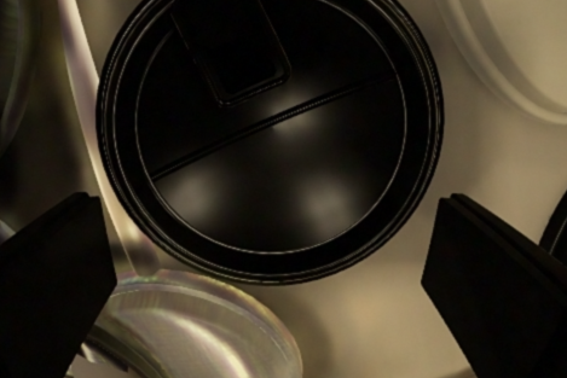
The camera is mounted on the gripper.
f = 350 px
Estimate how far the white lid at (531, 0) sits to the left or right of the gripper tips. I need it in millimetres.
Answer: right: 67
Side offset from my fingertips to the surface at (214, 298)? I need it in millimetres.
Answer: left: 15
in the cam frame, jaws up or down toward the white lid at (531, 0)
Answer: up
